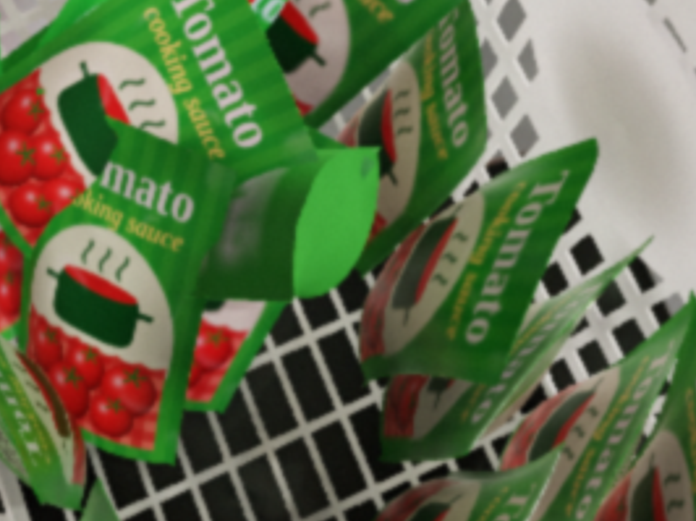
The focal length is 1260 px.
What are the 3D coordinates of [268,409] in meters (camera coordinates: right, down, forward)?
(-0.042, 0.077, 0.657)

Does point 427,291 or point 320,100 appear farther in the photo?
point 320,100

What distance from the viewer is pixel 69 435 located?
1.907ft

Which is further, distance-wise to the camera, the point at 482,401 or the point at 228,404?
the point at 228,404

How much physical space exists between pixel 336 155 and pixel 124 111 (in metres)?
0.103

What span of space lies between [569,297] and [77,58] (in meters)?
0.253

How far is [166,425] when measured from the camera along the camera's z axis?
60.8 cm

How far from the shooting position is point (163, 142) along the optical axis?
1.887 ft

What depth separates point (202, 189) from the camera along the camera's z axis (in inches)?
22.48

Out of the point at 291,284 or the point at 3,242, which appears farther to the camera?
the point at 3,242

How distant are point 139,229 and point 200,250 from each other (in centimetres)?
3.1

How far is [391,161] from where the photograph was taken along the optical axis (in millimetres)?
615

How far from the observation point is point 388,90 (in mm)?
629

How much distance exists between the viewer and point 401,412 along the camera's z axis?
1.955 ft

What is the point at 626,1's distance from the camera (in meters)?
0.465

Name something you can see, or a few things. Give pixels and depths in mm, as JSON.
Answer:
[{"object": "green tomato sauce pouch", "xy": [22, 414], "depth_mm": 515}, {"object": "white plastic basket", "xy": [579, 22], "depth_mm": 502}]

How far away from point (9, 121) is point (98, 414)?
148 mm

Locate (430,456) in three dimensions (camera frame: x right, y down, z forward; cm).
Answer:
(3.4, 8.2, 53.8)
